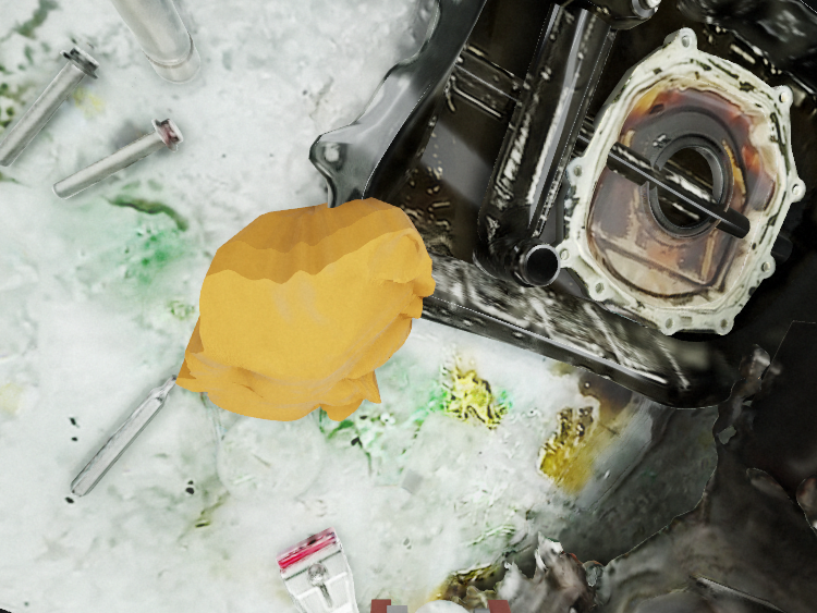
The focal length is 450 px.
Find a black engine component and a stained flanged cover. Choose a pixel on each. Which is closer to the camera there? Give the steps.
Black engine component: pixel (557, 89), depth ≈ 24.3 cm
Stained flanged cover: pixel (702, 102), depth ≈ 29.6 cm
Comparison: 24.3 < 29.6
Closer to the camera: black engine component
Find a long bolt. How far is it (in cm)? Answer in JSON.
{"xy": [64, 191], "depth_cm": 22.0}
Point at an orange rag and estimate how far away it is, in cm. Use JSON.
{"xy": [326, 338], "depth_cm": 16.7}
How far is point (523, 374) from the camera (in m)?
0.307
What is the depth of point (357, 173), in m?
0.212
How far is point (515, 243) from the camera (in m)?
0.233
